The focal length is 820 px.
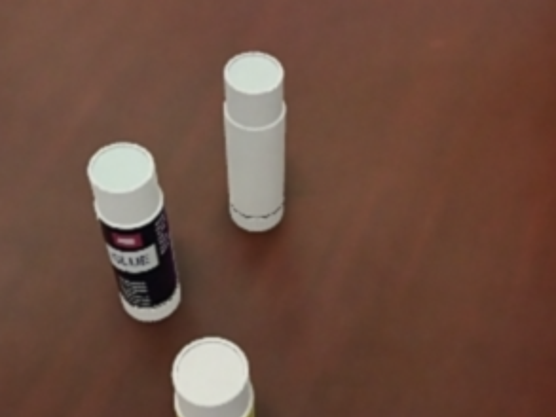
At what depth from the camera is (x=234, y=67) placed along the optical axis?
0.318m

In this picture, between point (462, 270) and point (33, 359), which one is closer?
point (33, 359)

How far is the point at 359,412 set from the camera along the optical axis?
326 mm

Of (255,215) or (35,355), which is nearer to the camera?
(35,355)

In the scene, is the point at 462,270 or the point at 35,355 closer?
the point at 35,355

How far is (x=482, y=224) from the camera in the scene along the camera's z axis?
383mm

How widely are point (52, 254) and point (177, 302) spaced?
2.48 inches

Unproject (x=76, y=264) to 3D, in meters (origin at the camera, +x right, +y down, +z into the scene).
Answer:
(-0.089, 0.025, 0.368)

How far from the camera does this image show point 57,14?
46.5 cm

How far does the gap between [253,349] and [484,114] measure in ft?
0.594

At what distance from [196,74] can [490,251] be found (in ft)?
0.591

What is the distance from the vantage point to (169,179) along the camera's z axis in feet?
1.303

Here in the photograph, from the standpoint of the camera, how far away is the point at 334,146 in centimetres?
41.1

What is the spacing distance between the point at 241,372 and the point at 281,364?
9.9cm

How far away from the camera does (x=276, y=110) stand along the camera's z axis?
321 mm

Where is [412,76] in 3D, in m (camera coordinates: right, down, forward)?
(0.073, -0.071, 0.441)

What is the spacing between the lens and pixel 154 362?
0.339 metres
